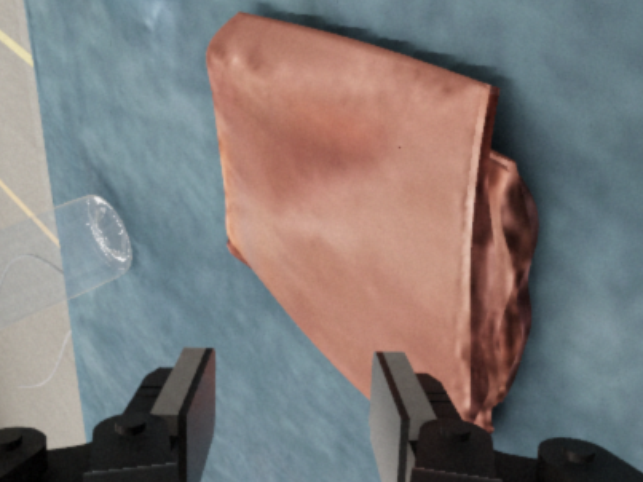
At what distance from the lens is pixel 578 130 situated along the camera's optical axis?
18.3 cm

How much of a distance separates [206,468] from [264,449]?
9.7cm

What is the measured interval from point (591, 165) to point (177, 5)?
19.0 centimetres

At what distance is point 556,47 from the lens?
0.587 feet

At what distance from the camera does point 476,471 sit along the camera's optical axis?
0.100m

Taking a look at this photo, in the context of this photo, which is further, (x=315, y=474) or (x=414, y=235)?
(x=315, y=474)

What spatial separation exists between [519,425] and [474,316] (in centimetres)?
6.1

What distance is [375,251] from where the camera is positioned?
0.213m

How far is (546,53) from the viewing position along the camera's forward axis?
0.181 metres

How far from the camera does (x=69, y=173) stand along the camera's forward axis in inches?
17.37

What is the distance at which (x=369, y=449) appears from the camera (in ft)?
1.034

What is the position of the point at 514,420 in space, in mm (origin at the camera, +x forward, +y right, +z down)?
(242, 70, 65)

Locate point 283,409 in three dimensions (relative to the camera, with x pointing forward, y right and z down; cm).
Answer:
(35.9, -2.1, 9.1)

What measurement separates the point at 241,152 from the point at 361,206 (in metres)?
0.063

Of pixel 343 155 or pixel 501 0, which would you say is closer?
pixel 501 0

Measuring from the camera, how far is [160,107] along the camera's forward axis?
12.98 inches

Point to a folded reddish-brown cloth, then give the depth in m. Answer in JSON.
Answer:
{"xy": [359, 244], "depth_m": 0.217}

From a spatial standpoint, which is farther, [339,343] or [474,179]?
[339,343]
